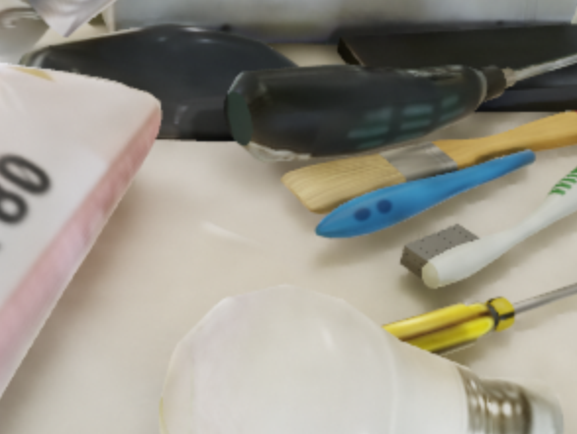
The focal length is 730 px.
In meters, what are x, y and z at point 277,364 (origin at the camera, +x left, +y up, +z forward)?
(0.002, -0.027, 0.136)

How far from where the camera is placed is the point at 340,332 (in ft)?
0.47

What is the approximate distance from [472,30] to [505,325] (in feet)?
0.71

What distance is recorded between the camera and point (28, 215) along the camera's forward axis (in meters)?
0.17

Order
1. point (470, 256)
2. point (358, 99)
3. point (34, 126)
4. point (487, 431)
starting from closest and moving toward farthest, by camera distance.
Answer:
point (487, 431) < point (34, 126) < point (470, 256) < point (358, 99)

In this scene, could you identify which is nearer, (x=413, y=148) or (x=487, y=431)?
(x=487, y=431)

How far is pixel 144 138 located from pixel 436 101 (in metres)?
0.12

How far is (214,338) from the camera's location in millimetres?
144

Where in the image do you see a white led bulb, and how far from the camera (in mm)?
(346,433), 135 mm

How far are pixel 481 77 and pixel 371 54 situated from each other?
0.206 feet

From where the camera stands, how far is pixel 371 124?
27.3cm

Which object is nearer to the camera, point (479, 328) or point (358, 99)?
point (479, 328)

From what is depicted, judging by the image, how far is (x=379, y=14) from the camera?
14.56 inches

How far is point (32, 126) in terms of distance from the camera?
187 mm

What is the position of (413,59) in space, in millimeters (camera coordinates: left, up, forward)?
(-60, 75, 350)

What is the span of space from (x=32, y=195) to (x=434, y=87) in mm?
164

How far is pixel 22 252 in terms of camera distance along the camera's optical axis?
0.17 m

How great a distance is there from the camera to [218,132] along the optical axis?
28.8 cm
